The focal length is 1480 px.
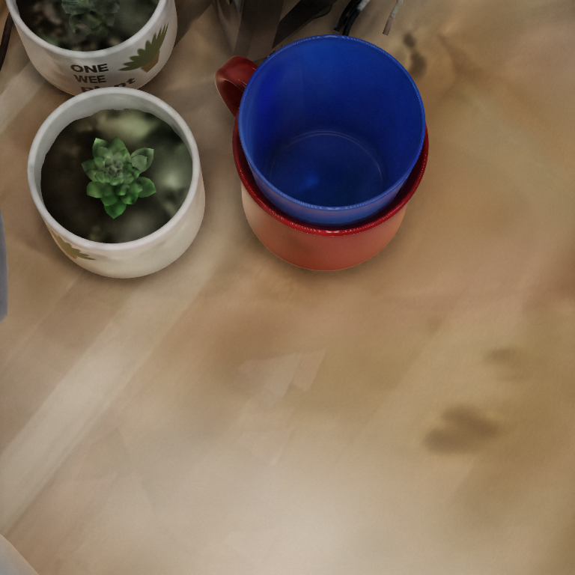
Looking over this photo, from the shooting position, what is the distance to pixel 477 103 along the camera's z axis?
29.84 inches

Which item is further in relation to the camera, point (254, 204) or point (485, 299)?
point (485, 299)

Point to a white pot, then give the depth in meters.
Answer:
(135, 147), 0.711 meters

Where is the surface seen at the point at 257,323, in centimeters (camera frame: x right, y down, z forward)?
(-1.5, 1.8, 72.8)

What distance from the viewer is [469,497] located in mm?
708

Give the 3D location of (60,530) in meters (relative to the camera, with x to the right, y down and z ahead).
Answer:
(-0.108, 0.115, 0.702)

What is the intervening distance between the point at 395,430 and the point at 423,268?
0.270 ft

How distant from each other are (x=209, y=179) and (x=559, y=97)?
0.604 feet

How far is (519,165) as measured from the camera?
2.460ft

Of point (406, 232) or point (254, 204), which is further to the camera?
point (406, 232)

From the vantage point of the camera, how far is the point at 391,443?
71.4cm

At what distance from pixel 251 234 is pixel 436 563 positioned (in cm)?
18.4

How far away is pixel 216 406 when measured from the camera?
28.26 inches

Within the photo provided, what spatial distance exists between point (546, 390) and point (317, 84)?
0.607 ft

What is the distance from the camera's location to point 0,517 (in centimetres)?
70.3

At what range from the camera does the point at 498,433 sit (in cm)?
71.6

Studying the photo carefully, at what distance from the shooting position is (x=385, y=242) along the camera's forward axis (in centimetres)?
72.4
